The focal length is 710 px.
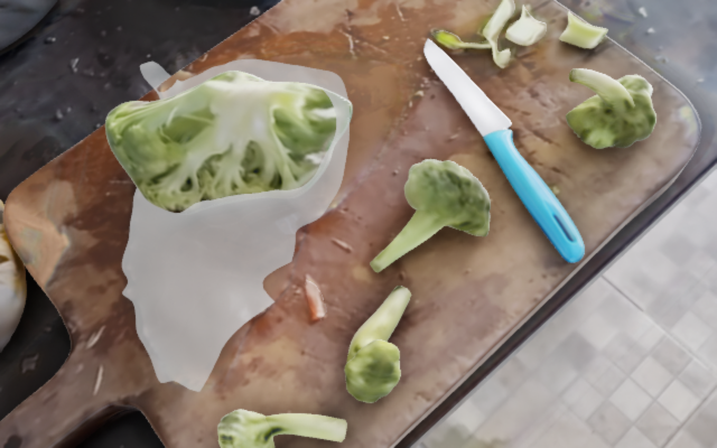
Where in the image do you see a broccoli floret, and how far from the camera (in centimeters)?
[599,115], 42.9 centimeters

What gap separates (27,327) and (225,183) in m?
0.157

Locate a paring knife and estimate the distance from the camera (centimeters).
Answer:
(546, 211), 42.3 centimeters

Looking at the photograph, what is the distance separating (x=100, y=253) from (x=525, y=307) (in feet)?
0.849

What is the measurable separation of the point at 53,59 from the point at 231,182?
0.694 ft

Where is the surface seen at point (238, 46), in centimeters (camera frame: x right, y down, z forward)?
(-8.5, -12.5, 50.0)

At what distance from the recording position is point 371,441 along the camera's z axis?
0.381m

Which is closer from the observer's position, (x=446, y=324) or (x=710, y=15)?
(x=446, y=324)

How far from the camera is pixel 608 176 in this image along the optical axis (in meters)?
0.442

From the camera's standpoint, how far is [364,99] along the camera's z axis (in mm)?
476

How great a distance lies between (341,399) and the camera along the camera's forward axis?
1.283 ft

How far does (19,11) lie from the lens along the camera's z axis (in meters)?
0.518

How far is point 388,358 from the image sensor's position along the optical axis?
1.214ft

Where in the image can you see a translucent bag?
(197,309)

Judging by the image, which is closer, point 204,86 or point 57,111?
point 204,86

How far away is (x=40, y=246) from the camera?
0.440 meters

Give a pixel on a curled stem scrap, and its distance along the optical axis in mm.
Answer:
(493, 27), 488 mm

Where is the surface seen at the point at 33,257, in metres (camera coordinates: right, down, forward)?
(-0.201, 0.020, 0.437)

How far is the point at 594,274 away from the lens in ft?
1.452

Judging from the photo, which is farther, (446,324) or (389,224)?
(389,224)

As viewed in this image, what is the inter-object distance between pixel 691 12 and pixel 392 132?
0.829 feet
